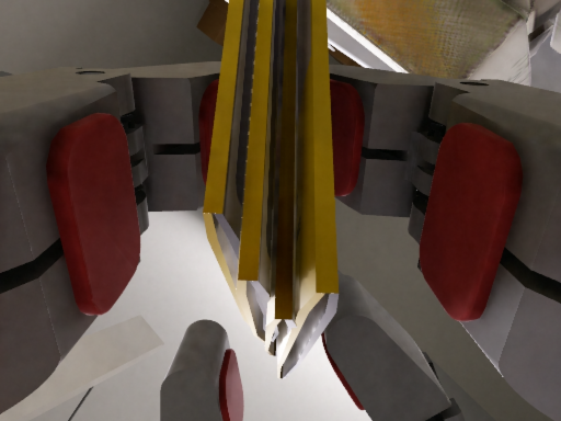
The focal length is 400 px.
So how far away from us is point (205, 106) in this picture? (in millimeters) 97 mm.
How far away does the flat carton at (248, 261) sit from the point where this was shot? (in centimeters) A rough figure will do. 4 cm.
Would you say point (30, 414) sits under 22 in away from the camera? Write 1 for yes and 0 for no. 0
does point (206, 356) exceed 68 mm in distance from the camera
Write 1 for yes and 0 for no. 1
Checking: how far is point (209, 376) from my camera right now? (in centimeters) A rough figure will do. 14 cm.
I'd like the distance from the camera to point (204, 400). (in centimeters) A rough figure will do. 14 cm.
